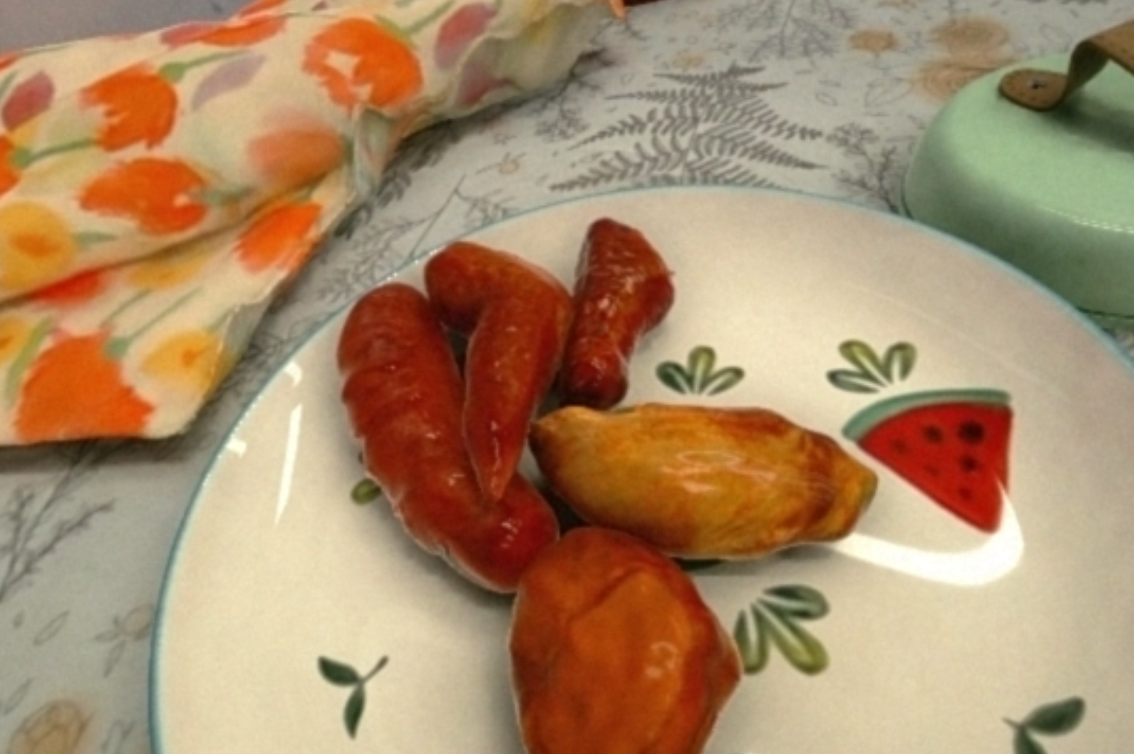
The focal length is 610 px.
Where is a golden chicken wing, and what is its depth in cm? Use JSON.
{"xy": [666, 475], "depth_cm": 11.4}
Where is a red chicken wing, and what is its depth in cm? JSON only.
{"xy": [516, 303], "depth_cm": 14.3}
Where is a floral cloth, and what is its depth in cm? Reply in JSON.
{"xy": [94, 244], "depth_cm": 21.2}
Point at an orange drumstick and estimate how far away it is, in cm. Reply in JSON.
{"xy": [636, 676], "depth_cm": 9.0}
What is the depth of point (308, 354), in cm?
16.5
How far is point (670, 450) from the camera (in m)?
0.12
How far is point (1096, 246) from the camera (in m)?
0.15
